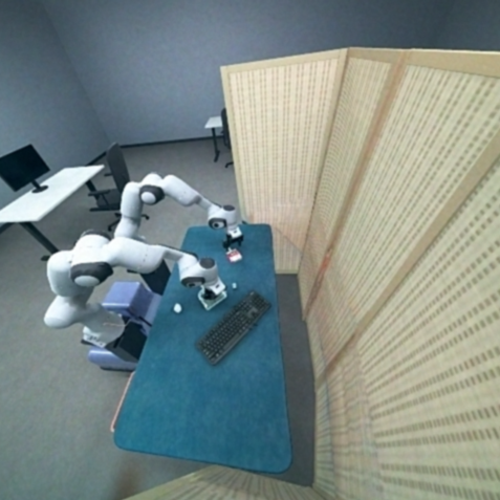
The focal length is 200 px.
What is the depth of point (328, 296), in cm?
119.7
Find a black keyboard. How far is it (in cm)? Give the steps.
Location: (242, 313)
Edge pixels: (203, 356), (263, 297)
Apparent size = √((263 - 203)² + (356 - 297)²) = 84 px
Actual size ≈ 44.2 cm
Distance = focal length × actual size / apparent size = 200 × 44.2 / 84 = 105.2 cm
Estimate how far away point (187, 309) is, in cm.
117.1
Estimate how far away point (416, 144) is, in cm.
52.6
